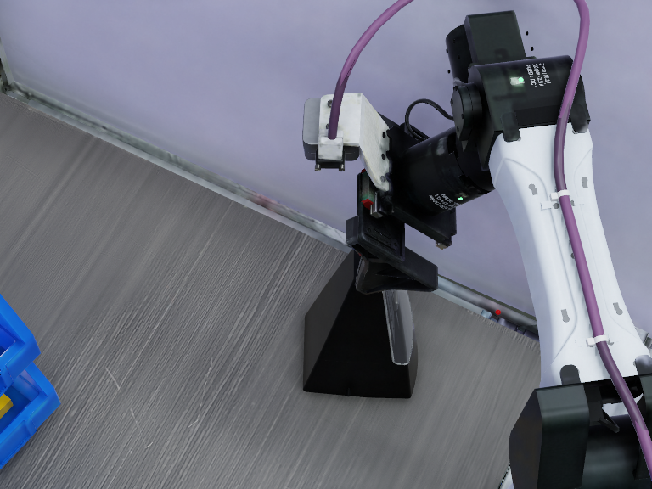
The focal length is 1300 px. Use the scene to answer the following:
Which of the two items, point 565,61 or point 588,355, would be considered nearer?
point 588,355

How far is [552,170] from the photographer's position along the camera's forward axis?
2.771 ft

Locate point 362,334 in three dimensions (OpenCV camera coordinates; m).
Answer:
(0.033, 0.083, 1.196)

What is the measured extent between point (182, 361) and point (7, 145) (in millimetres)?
329

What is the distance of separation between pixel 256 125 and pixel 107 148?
181mm

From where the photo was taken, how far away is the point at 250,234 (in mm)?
1378

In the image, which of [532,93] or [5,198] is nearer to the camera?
[532,93]

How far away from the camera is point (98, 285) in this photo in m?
1.344

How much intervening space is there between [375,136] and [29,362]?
1.290 ft

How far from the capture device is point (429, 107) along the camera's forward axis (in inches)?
46.91

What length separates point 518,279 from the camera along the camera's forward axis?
137.0 centimetres

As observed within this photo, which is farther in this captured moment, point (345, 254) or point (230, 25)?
point (345, 254)

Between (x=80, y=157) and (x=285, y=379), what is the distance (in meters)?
0.347

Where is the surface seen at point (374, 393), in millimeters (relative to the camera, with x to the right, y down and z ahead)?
(48, 147, 1281)

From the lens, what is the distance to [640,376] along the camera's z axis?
0.784 m

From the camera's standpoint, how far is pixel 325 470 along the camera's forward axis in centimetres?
125.3

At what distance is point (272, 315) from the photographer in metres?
1.332
